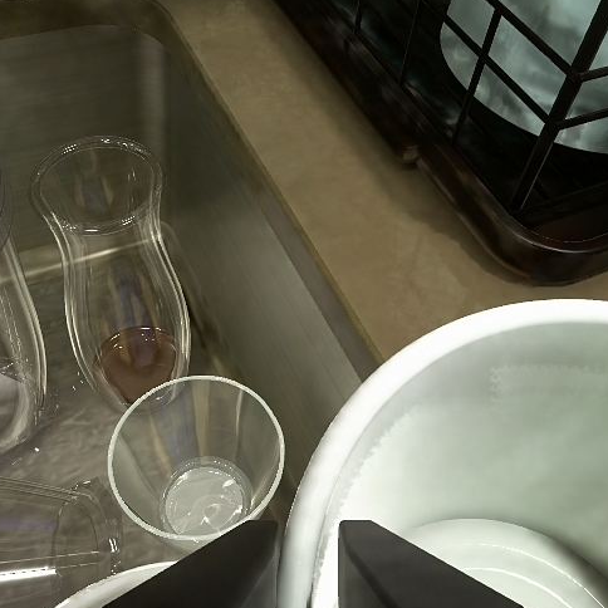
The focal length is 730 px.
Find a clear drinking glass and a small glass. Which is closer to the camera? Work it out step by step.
Clear drinking glass: pixel (106, 261), depth ≈ 30.2 cm
Small glass: pixel (166, 479), depth ≈ 36.9 cm
Comparison: 30.2 < 36.9
Closer: clear drinking glass
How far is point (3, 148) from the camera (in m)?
0.390
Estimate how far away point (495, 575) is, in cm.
14.4
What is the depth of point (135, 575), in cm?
28.8
